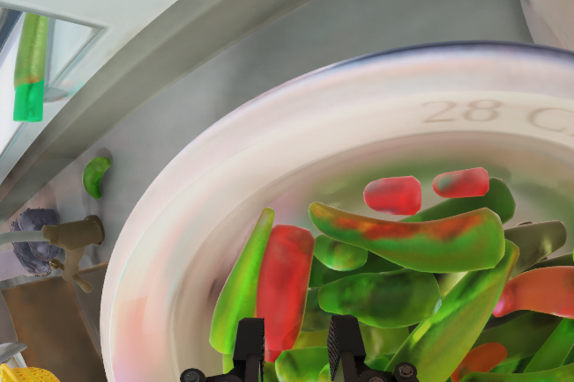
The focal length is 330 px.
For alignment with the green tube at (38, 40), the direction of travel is left.
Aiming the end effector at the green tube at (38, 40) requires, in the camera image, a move up.
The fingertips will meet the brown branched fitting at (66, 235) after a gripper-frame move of 19.3cm left, 6.1cm down and 12.0cm forward.
